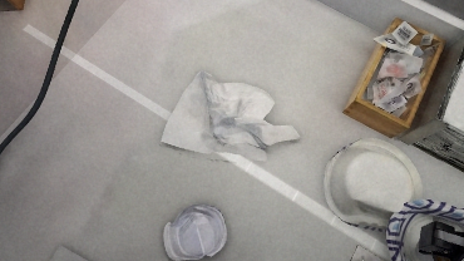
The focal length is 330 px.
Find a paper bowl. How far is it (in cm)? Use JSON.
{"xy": [369, 182], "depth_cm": 49.3}
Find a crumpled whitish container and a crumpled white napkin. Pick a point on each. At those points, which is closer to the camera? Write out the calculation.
Crumpled whitish container: at (207, 230), depth ≈ 49.0 cm
Crumpled white napkin: at (210, 103), depth ≈ 54.9 cm
Compare the depths: 49.0 < 54.9
Answer: crumpled whitish container
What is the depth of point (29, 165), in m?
0.530
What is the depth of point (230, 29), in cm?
62.6
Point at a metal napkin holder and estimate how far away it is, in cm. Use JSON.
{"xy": [419, 127], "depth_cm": 49.1}
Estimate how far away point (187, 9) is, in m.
0.640
